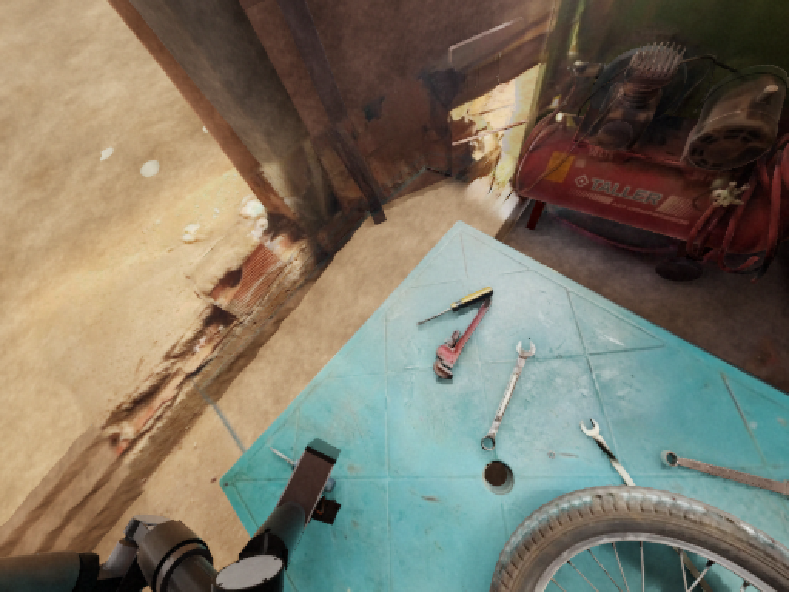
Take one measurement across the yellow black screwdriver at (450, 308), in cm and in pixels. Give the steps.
Physical size ≈ 16.9 cm
Endpoints: (416, 324), (492, 289)
Size in pixels = sqrt((492 - 416)^2 + (324 - 289)^2) = 84 px
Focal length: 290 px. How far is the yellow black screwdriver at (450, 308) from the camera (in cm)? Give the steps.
Distance from the camera = focal length * physical size / size in pixels = 290 * 16.9 / 84 = 58.3 cm
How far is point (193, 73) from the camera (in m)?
0.786
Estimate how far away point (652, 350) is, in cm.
50.8
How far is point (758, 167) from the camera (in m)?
0.829
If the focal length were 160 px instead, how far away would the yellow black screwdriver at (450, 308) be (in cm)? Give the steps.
Distance from the camera = focal length * physical size / size in pixels = 160 * 16.9 / 84 = 32.2 cm
